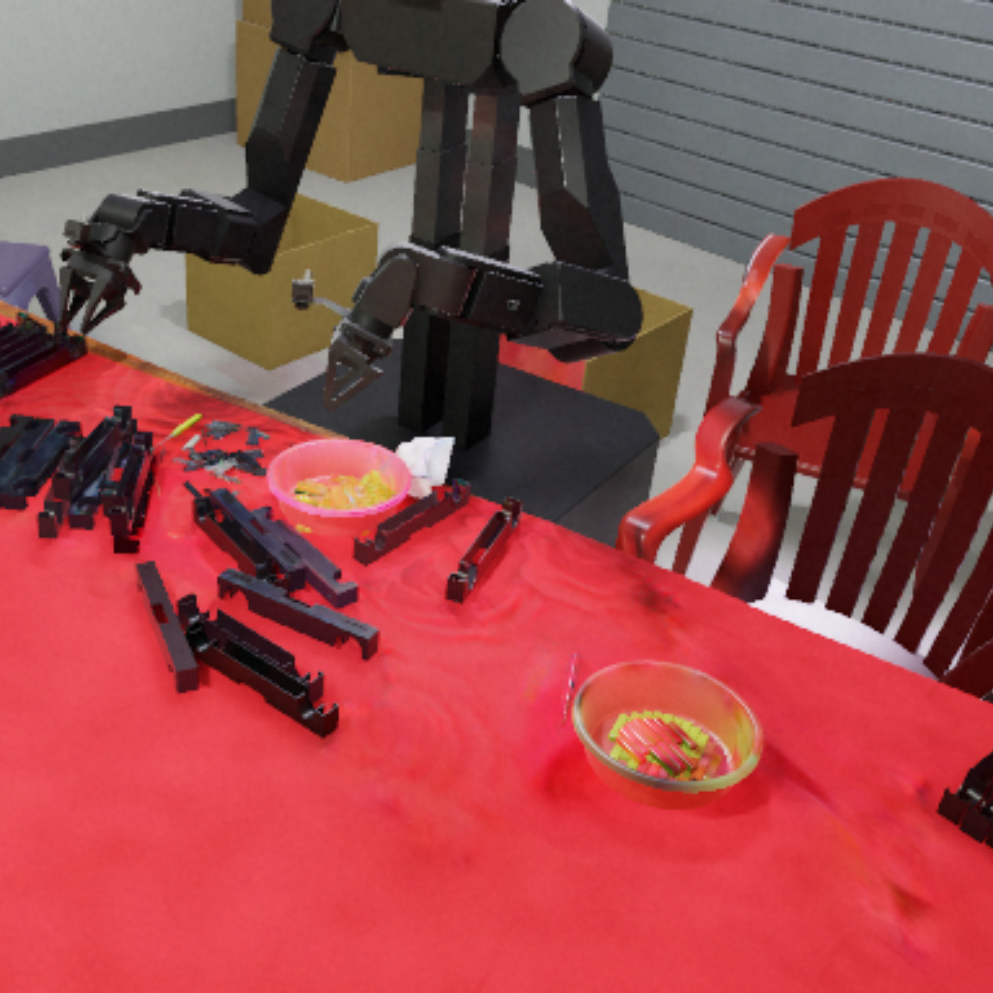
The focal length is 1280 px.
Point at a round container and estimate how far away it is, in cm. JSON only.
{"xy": [738, 722], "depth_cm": 120.8}
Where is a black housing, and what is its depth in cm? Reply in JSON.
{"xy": [19, 451], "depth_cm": 160.4}
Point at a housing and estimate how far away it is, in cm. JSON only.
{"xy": [321, 567], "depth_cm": 141.4}
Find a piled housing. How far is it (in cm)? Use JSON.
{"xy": [143, 440], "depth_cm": 159.3}
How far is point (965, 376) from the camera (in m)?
1.568
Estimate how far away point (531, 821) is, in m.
1.132
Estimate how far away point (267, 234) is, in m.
2.010
